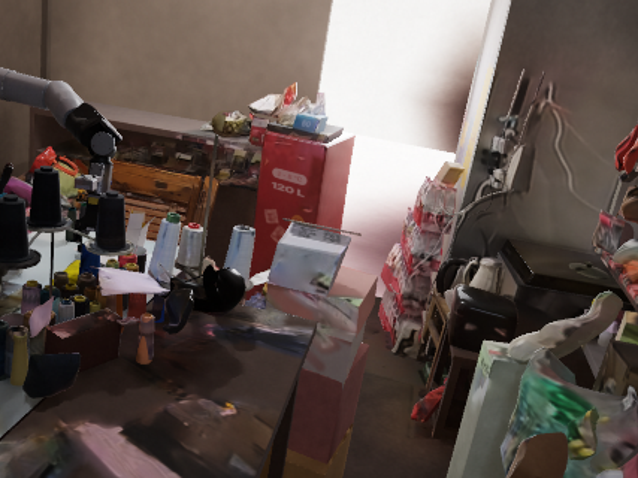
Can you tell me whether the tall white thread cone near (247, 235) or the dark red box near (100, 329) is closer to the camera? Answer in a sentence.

Of the tall white thread cone near (247, 235) and the dark red box near (100, 329), the one in front from the camera's view is the dark red box.

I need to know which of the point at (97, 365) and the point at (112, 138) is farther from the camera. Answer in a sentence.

Of the point at (97, 365) and the point at (112, 138), the one with the larger depth is the point at (112, 138).

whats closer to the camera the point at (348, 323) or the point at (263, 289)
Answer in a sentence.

Between the point at (348, 323) and the point at (263, 289), the one closer to the camera is the point at (348, 323).

